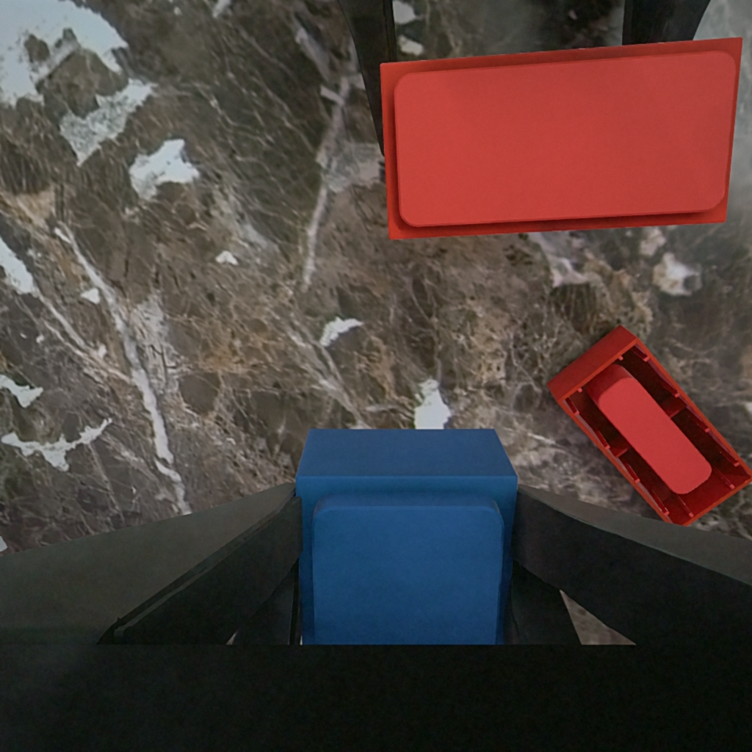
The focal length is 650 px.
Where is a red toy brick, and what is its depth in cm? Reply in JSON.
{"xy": [573, 124], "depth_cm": 11.6}
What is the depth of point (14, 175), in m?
0.226
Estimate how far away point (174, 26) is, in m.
0.209
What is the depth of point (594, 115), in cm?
11.5
